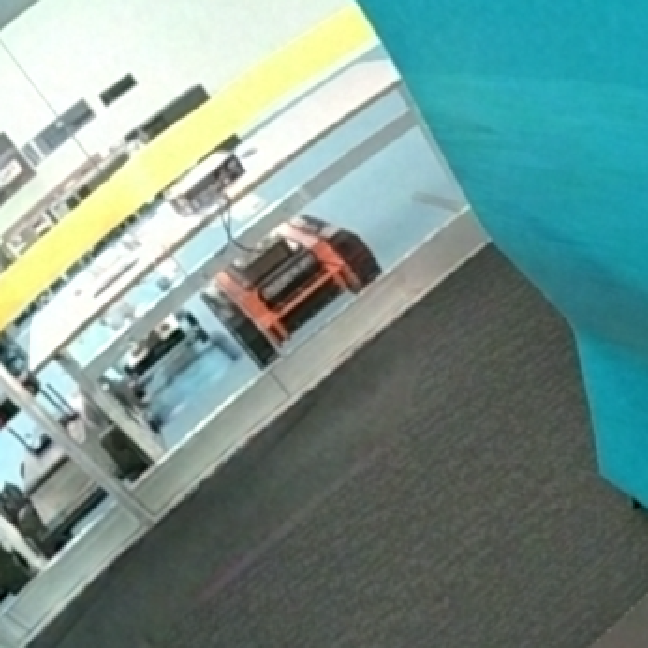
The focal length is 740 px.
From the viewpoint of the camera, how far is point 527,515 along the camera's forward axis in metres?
1.82

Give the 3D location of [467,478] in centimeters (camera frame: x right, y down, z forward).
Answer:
(41.1, 44.3, 205.8)

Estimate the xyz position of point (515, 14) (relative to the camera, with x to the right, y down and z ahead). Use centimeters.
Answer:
(20.5, -36.6, 78.7)

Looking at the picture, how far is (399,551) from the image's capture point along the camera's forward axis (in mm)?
1985

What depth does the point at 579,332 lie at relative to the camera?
1.42 meters

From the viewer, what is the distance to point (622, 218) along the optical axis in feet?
2.88

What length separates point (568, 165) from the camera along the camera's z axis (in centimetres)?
90.7

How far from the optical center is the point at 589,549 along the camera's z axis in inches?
63.73

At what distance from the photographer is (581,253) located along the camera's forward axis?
1.04m

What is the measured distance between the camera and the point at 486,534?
185.0 centimetres

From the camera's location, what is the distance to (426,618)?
1.74 metres
